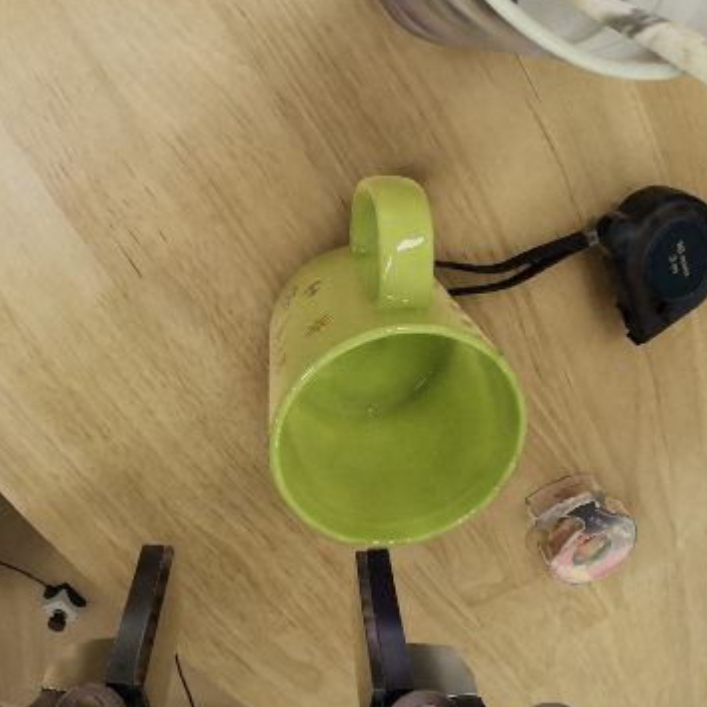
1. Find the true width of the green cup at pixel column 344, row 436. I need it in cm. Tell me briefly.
roughly 7.0 centimeters
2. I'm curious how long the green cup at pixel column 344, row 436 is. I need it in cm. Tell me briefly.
About 11.8 centimeters.
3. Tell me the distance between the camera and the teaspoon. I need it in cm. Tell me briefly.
Looks like 9.5 centimeters.
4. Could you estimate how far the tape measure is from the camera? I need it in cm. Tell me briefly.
Roughly 22.7 centimeters.
